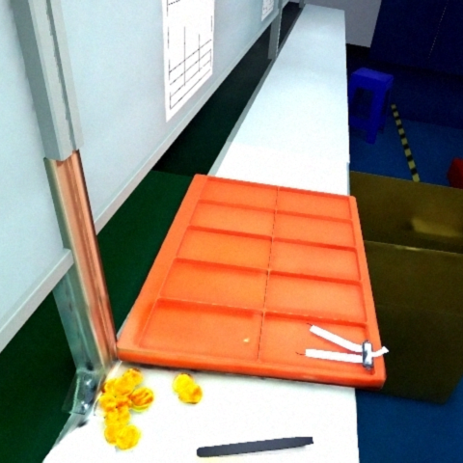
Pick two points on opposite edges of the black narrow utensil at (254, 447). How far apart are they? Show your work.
True size ~ 14.6 cm
Edge pixels: (196, 453), (313, 443)
Apparent size = sqrt((313 - 196)**2 + (453 - 443)**2) = 117 px
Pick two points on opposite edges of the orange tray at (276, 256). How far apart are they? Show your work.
True size ~ 38.6 cm
Edge pixels: (152, 266), (372, 292)
Apparent size = sqrt((372 - 152)**2 + (292 - 266)**2) = 222 px
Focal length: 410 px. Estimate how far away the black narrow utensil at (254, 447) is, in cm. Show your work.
Distance = focal length * true size / apparent size = 410 * 14.6 / 117 = 51.2 cm
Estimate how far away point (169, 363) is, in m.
0.591
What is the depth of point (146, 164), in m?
0.609
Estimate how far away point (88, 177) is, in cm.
46.4
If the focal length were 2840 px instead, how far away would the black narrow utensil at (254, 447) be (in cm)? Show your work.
Distance = focal length * true size / apparent size = 2840 * 14.6 / 117 = 354.4 cm
